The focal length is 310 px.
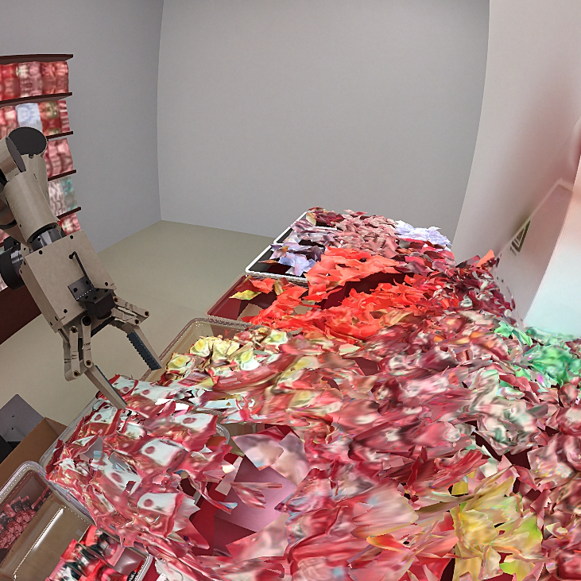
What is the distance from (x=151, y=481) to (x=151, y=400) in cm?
10.3

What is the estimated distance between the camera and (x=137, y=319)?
32.7cm

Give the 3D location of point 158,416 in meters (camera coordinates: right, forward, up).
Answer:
(-0.146, 0.301, -0.139)

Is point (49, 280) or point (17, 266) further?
point (17, 266)

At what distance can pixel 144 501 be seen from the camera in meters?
0.22

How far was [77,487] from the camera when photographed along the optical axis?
0.732 ft

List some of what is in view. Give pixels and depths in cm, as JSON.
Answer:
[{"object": "candy packet", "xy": [87, 564], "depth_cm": 23.1}]

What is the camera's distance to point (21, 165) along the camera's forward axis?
242 millimetres

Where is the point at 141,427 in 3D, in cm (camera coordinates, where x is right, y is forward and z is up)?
(-16.4, 29.1, -15.0)

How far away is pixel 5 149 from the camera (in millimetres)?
207

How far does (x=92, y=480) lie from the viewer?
0.23 metres

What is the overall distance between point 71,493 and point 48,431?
46.8cm

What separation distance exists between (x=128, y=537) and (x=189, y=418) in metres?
0.15

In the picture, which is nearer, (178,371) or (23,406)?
(178,371)

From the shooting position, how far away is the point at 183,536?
20.5 centimetres

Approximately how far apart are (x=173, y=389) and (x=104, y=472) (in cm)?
13.1

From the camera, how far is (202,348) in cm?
46.1

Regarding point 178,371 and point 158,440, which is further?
point 178,371
